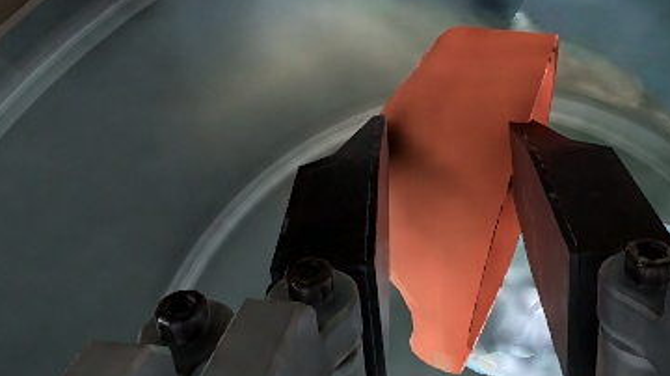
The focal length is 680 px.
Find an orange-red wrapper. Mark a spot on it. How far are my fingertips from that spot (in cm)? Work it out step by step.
Where the fingertips would meet: at (442, 123), depth: about 13.8 cm
Orange-red wrapper: at (458, 168), depth: about 12.5 cm
Forward = object depth - fingertip depth = 12.5 - 13.8 = -1.3 cm
Right of the fingertips: about 0.2 cm
Down from the fingertips: about 0.8 cm
Distance = sqrt(forward^2 + right^2 + down^2) = sqrt((-1.3)^2 + 0.2^2 + 0.8^2) = 1.5 cm
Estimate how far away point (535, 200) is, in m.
0.10
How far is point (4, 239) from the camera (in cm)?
17.7
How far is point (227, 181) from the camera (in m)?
0.26
